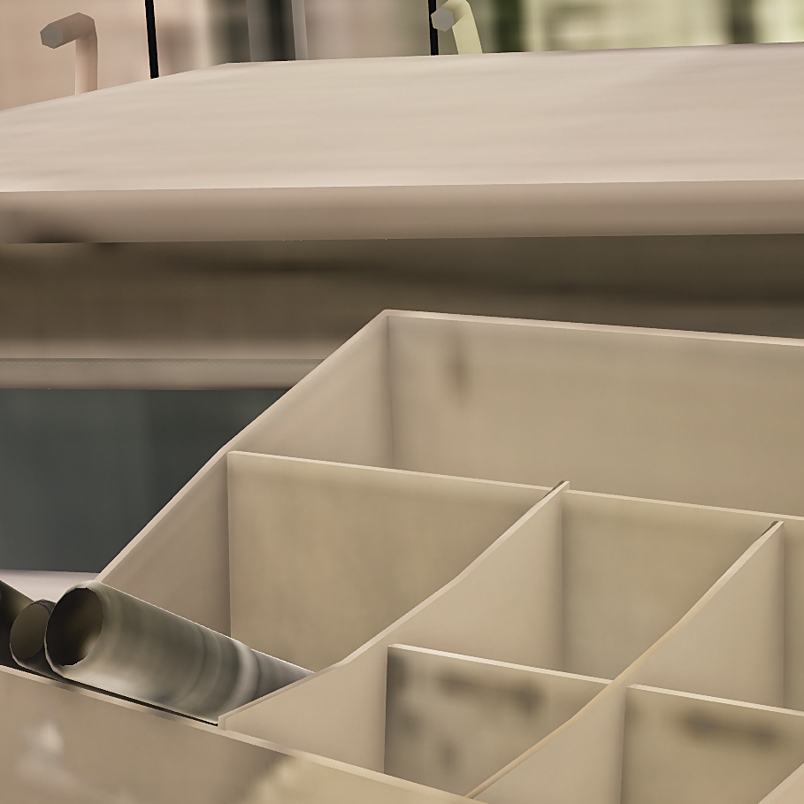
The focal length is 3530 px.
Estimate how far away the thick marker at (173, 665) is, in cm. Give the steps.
Physical size ~ 1.8 cm
Edges: (156, 705), (192, 621)
Apparent size = sqrt((192 - 156)**2 + (705 - 621)**2) = 91 px
Distance = focal length * physical size / apparent size = 3530 * 1.8 / 91 = 69.8 cm
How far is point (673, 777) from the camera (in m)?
0.656
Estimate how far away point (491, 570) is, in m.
0.722
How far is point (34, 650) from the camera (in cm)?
69.8
